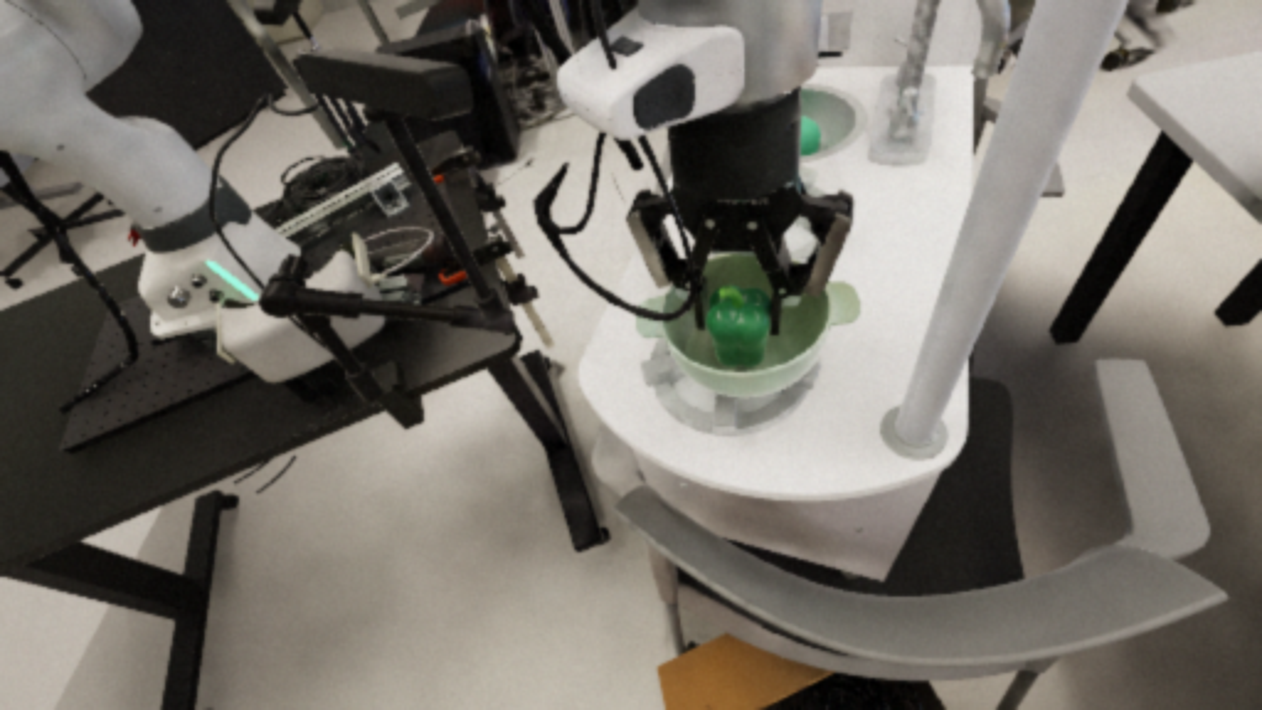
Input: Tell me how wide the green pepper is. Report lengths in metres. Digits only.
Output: 0.041
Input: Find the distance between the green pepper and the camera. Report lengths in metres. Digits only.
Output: 0.390
